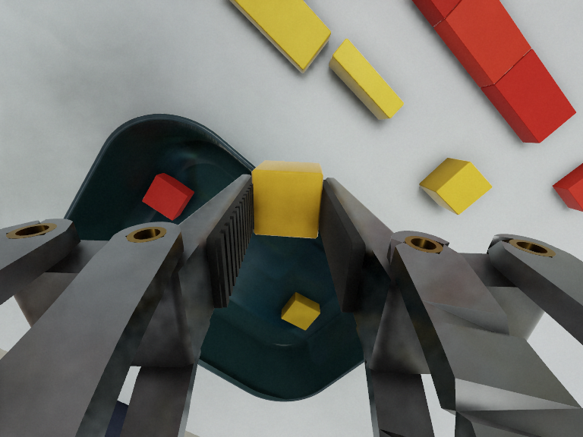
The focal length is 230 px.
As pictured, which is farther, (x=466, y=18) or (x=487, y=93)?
(x=487, y=93)

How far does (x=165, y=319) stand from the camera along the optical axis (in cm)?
4.0

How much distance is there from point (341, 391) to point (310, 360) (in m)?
0.106

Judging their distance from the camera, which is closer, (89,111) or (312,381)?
(89,111)

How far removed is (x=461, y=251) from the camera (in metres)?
0.216

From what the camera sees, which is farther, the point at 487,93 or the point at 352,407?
the point at 352,407

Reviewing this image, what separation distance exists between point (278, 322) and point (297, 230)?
0.183 meters

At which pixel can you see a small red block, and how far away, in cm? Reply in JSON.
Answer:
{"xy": [170, 202], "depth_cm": 18.7}

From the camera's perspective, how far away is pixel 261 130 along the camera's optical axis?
0.593 ft

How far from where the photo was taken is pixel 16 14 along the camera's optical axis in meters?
0.157

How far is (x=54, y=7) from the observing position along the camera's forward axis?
0.155 meters

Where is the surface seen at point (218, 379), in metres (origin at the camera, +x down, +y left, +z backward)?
(0.203, 0.092, -0.288)

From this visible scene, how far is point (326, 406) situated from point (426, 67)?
386mm

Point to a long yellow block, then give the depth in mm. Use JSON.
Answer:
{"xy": [292, 15], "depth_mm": 144}

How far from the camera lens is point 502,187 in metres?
0.193

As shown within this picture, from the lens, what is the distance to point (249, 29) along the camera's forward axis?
15.7 cm

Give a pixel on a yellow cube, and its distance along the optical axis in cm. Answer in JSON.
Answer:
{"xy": [294, 194], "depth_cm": 9.5}

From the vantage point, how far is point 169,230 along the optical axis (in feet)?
0.135

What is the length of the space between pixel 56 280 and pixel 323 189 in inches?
3.14

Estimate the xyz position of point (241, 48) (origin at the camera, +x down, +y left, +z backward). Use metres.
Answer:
(-0.120, 0.035, -0.162)
